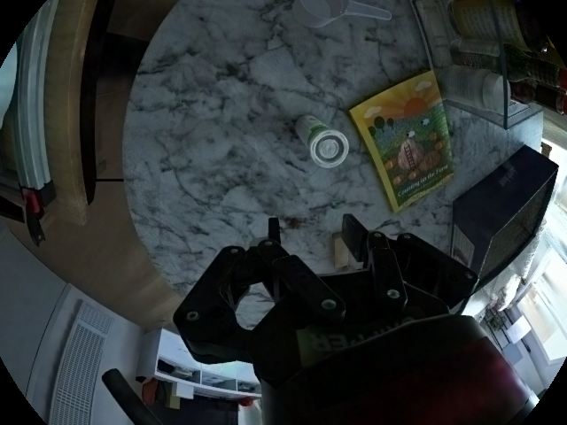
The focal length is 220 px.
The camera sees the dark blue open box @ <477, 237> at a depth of 0.29 meters.
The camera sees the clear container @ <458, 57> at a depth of 0.14 meters.
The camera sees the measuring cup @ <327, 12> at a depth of 0.16 meters.
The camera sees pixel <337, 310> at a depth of 0.07 meters.
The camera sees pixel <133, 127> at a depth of 0.21 meters.
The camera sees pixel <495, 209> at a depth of 0.27 meters.
